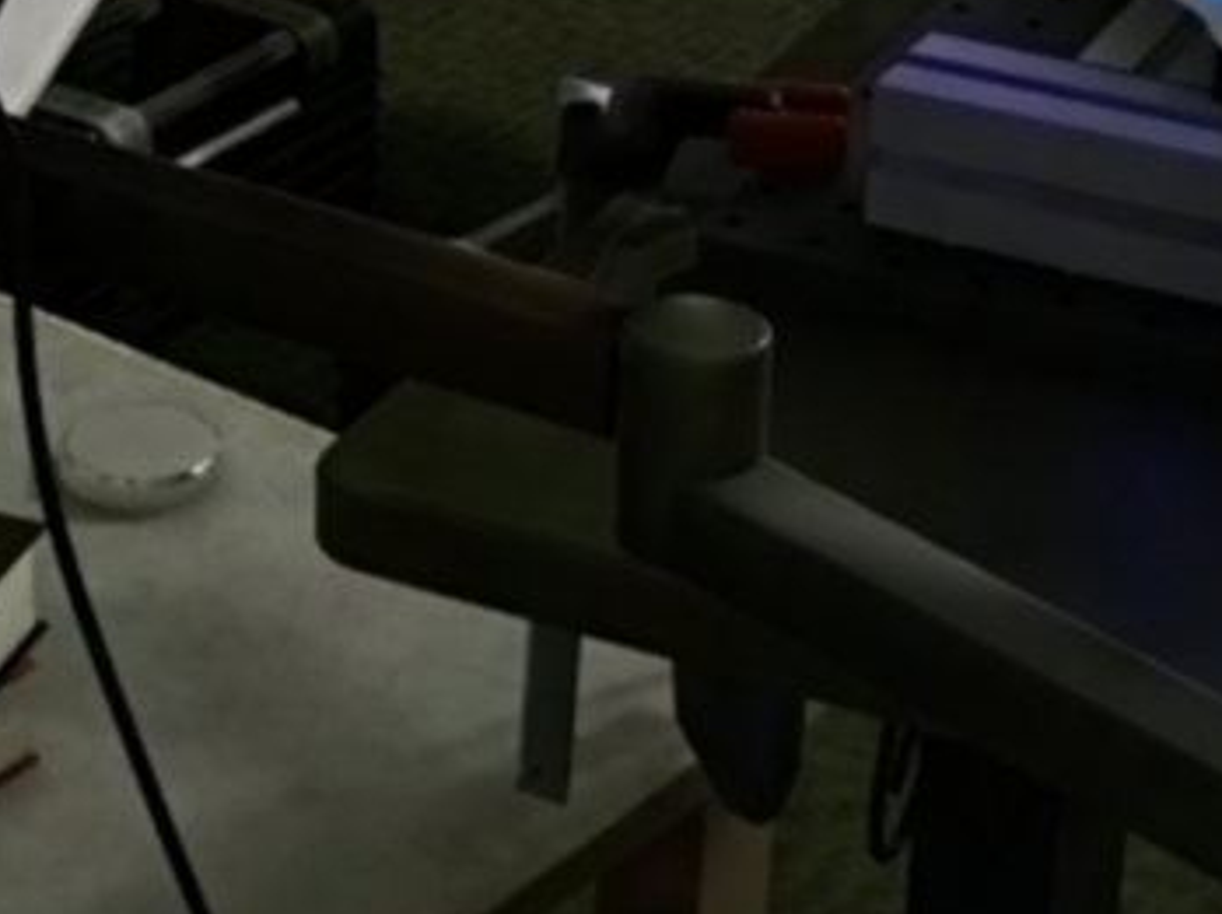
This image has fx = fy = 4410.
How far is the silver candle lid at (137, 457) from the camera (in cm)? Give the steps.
Real size ~ 6.3 cm
Edge pixels: (60, 457), (223, 457)
Size in the image = 223 - 60 = 163 px
Depth = focal length * real size / size in the image = 4410 * 6.3 / 163 = 170.4 cm
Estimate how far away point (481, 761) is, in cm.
155.9
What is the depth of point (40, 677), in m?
1.598
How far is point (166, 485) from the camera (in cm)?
170.6
